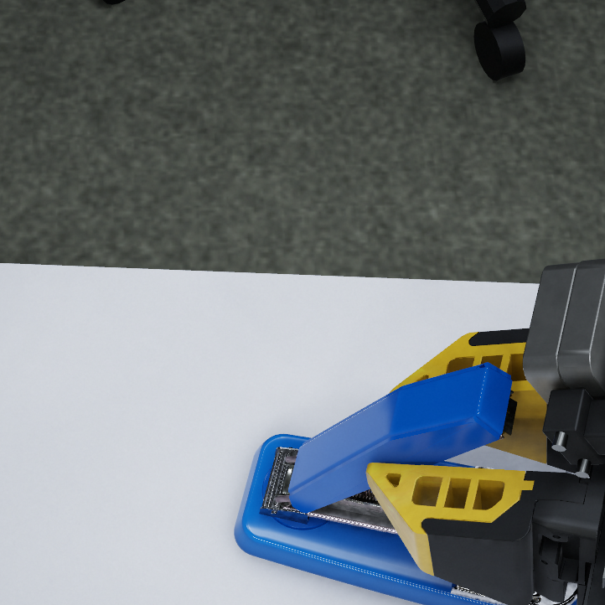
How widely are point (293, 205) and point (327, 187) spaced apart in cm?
3.6

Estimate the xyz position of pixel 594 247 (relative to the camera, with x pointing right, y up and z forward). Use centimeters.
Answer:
(25.8, 4.9, 150.0)

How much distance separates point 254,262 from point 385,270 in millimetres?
114

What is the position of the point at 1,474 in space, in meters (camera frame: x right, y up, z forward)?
(-0.117, -0.067, 0.663)

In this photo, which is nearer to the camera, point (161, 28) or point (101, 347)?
point (101, 347)

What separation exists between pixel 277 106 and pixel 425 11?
0.602ft

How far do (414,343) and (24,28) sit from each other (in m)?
0.982

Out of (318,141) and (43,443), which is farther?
(318,141)

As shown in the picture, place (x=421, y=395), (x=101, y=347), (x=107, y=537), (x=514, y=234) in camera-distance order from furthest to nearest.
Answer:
1. (x=514, y=234)
2. (x=101, y=347)
3. (x=107, y=537)
4. (x=421, y=395)

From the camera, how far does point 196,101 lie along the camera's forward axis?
1.560 meters

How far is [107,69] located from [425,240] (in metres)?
0.339

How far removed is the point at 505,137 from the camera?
61.25 inches

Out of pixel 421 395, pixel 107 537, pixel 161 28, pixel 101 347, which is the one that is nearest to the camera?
pixel 421 395

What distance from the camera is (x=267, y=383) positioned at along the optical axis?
689 millimetres

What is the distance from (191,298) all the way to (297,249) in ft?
2.558

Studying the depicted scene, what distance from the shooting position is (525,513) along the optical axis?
1.790 ft

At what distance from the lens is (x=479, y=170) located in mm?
1536

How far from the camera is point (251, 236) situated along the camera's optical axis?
148.9 centimetres

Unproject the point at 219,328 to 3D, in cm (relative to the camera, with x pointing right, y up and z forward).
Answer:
(-3.4, -1.1, 70.1)

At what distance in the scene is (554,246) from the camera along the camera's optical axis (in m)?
1.498

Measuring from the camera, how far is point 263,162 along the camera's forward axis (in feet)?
5.017

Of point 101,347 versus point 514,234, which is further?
point 514,234

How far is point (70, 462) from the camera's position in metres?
0.667
